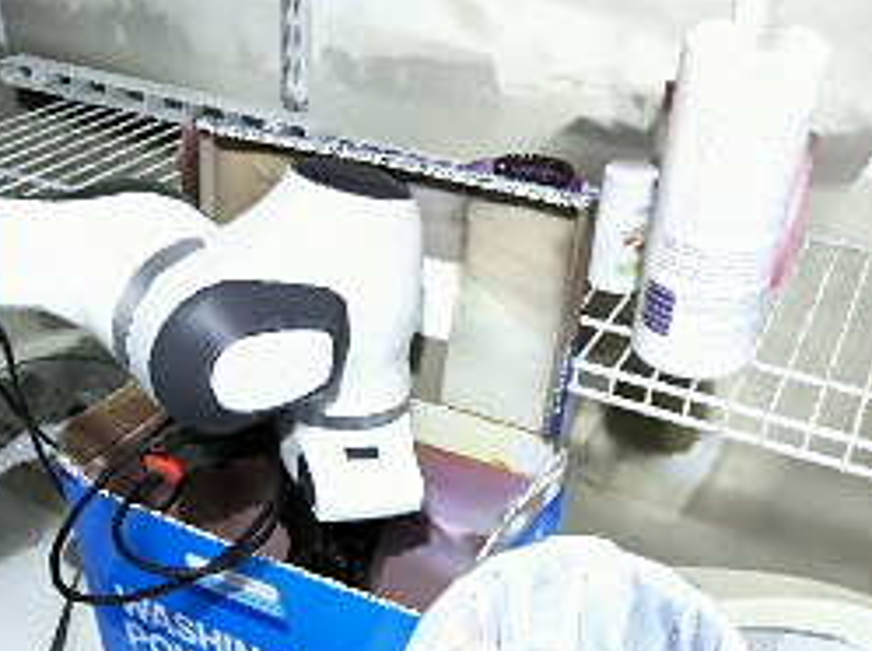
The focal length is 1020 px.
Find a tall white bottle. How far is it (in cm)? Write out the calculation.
Location: (737, 225)
Edge pixels: (673, 104), (808, 138)
Size in the image = sqrt((808 - 673)**2 + (138 - 104)**2) = 139 px
True size ~ 7.9 cm
Depth = focal length * true size / size in the image = 1020 * 7.9 / 139 = 58.0 cm
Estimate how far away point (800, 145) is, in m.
0.580
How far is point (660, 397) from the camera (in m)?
1.033
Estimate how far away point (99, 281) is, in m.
0.541
